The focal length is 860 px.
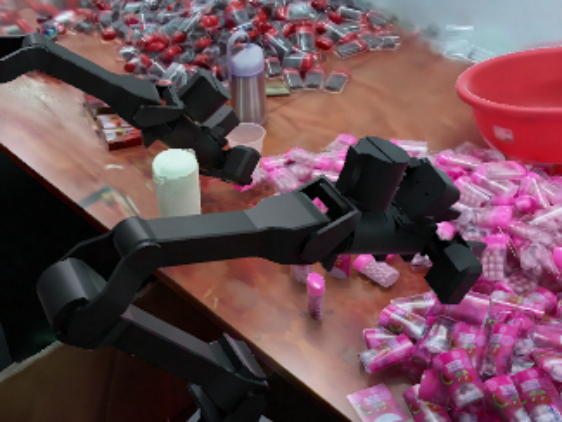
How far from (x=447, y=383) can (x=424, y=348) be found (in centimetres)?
6.6

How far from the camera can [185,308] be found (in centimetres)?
154.6

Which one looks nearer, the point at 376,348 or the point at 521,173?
the point at 376,348

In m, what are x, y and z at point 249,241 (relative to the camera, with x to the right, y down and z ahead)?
(-0.032, 0.030, 0.875)

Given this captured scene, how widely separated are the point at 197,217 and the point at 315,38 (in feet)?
3.709

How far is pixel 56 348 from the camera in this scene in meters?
1.340

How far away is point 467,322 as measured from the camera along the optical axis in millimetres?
1158

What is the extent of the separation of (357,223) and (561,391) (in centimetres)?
35.4

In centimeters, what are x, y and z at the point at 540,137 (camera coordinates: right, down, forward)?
(41.6, -12.0, 143.4)

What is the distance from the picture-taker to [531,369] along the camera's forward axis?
1.076 m

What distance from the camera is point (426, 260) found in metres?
1.327

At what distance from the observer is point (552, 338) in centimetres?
112.0

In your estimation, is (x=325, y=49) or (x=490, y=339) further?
(x=325, y=49)

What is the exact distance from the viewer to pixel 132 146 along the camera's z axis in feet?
5.309

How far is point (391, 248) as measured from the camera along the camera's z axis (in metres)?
0.972

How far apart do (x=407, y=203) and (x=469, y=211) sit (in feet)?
1.340

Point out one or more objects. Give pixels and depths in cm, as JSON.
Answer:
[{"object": "white thermos bottle", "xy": [178, 185], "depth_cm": 125.9}, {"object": "pink packaging", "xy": [389, 346], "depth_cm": 117.4}, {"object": "red plastic basin", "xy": [528, 111], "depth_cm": 139.6}]

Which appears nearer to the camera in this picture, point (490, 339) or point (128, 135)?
point (490, 339)
